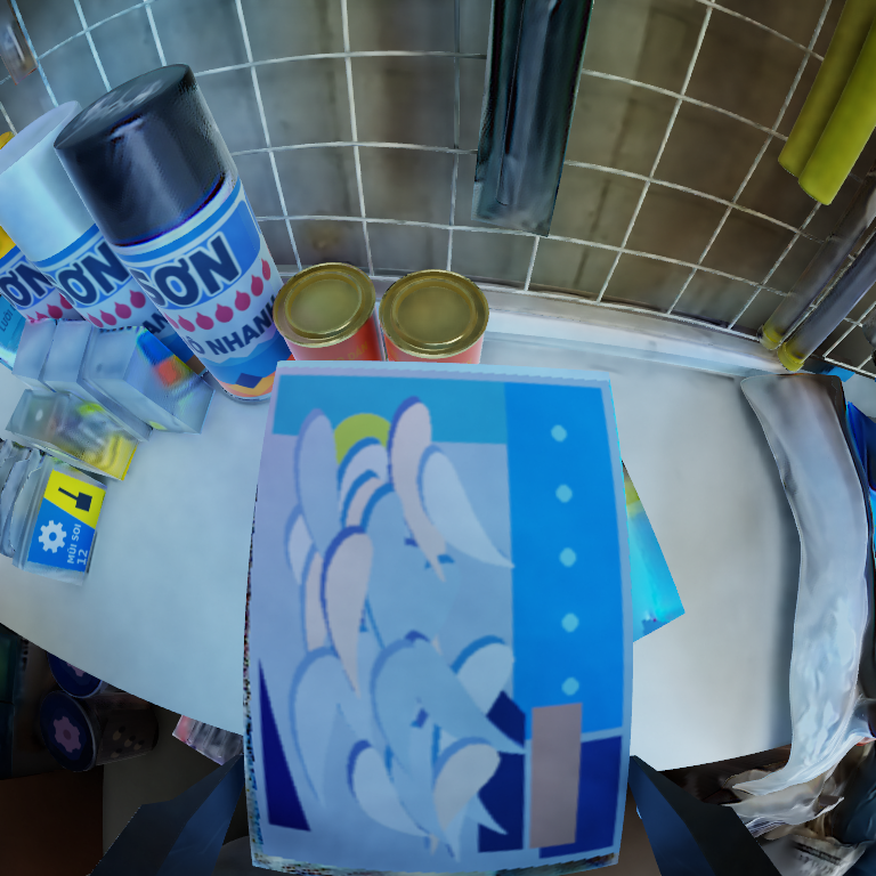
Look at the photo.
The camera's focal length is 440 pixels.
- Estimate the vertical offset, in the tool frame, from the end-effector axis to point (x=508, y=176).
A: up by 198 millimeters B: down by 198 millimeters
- A
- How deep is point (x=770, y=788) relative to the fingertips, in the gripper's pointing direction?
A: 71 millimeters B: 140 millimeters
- A
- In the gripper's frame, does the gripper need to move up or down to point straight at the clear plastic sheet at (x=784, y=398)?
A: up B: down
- A
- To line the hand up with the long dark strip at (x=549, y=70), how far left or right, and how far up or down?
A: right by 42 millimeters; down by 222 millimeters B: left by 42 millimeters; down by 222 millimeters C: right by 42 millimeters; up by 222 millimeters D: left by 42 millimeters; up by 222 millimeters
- C
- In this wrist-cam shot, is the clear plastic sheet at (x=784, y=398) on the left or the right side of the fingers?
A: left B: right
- B
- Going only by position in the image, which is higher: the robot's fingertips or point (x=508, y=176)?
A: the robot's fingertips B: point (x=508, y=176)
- B
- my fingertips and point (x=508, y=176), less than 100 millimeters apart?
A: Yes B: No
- B
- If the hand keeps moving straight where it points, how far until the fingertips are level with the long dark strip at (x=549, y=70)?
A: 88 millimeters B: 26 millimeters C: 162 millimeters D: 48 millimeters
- B
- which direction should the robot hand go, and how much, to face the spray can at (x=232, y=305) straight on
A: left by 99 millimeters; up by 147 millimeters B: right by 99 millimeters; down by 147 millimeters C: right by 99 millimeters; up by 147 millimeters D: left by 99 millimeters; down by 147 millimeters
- A
